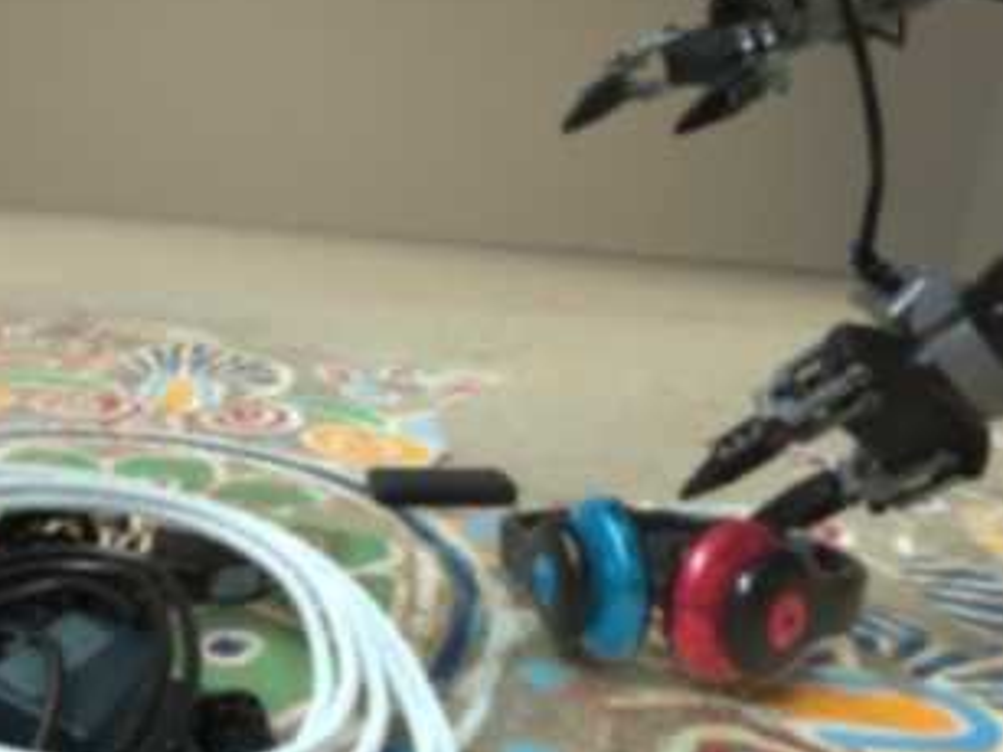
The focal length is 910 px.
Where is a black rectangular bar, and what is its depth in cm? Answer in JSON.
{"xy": [426, 485], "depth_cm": 59.8}
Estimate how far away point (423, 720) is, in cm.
28.8
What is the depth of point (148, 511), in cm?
39.2
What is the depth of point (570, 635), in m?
0.404
